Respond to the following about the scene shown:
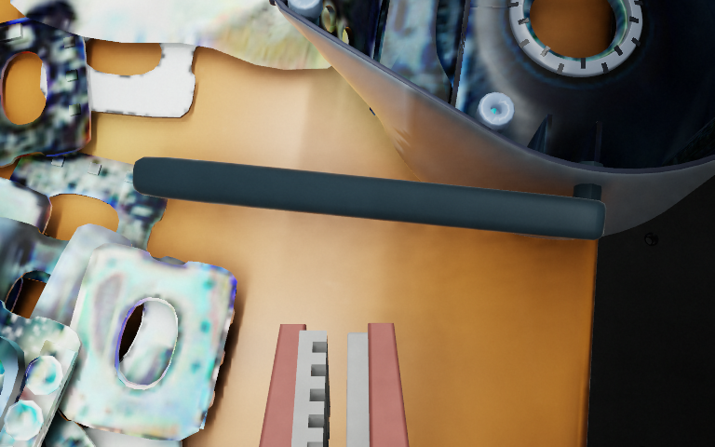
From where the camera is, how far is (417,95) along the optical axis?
18.1cm

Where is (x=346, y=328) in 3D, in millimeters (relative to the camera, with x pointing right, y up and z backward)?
(-3, -32, -226)

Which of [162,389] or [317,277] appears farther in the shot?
[317,277]

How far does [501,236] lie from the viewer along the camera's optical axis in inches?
9.18

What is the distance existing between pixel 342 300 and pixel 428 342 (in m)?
0.03

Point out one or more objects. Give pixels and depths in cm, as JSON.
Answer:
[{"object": "white plate", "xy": [117, 93], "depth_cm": 24.1}, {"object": "dark square plate", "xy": [60, 116], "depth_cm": 23.6}]

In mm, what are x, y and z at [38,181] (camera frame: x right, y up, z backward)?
(-100, 13, -235)

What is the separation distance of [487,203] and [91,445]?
0.417 feet

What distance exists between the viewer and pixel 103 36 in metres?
0.24

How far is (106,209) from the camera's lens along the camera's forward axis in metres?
0.23

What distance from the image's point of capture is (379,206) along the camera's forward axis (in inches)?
7.56

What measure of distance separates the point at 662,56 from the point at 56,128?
186 mm

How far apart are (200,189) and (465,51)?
0.09 metres

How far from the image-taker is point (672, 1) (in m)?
0.23

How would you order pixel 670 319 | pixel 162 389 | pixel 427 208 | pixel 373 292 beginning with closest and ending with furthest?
pixel 427 208
pixel 162 389
pixel 373 292
pixel 670 319

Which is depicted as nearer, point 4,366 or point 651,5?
point 4,366

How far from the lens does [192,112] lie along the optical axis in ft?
0.80

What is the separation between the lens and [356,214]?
0.20 m
